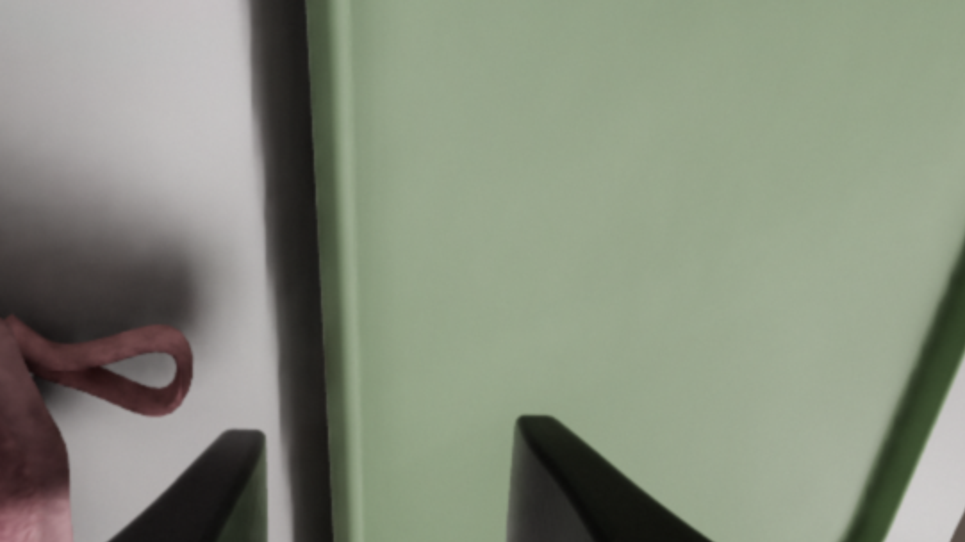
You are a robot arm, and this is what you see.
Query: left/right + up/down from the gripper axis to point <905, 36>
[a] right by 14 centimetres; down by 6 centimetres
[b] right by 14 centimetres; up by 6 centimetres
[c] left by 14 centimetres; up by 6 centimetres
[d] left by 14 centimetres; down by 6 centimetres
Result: [b]
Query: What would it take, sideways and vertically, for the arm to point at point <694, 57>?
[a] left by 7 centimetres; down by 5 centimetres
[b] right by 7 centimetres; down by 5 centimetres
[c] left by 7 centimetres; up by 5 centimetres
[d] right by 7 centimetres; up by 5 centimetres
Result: [d]
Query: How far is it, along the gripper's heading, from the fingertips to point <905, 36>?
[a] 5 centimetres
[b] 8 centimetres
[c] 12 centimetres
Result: [c]
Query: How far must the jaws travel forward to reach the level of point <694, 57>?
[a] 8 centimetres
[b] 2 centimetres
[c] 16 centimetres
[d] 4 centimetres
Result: [a]
